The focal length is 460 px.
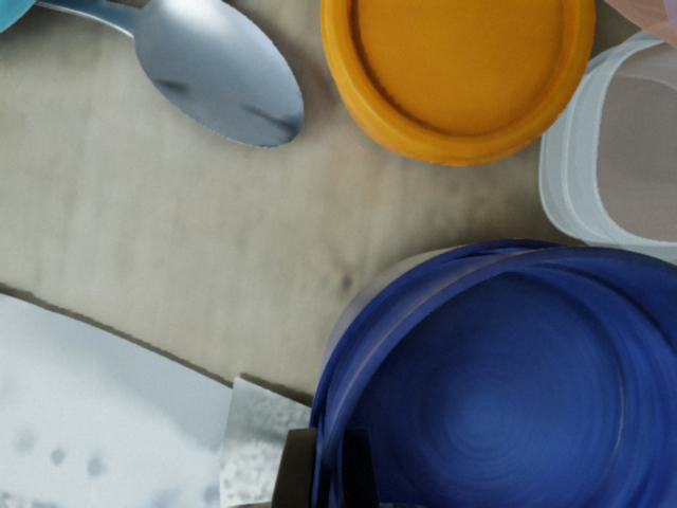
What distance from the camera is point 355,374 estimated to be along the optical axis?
3.71 inches

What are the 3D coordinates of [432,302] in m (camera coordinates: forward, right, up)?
(0.091, 0.018, -0.009)

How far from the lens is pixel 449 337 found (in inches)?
5.51

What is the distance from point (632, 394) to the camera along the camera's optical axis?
143mm

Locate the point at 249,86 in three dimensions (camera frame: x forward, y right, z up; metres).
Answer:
(0.151, -0.029, 0.055)

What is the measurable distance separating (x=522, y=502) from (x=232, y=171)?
0.143 m

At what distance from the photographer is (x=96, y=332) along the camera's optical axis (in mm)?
157

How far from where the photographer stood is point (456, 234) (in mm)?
170

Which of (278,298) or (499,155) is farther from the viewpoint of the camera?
(278,298)

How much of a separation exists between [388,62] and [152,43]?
0.080m

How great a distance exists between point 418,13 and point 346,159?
5.2cm

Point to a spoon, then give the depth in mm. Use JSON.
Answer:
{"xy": [227, 53], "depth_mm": 152}

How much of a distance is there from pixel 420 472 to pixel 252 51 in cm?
14.2

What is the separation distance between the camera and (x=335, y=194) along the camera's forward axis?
0.540 ft

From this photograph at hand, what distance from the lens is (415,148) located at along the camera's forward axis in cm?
13.0

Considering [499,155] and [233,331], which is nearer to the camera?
[499,155]

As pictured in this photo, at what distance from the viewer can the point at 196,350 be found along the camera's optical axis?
0.163 metres
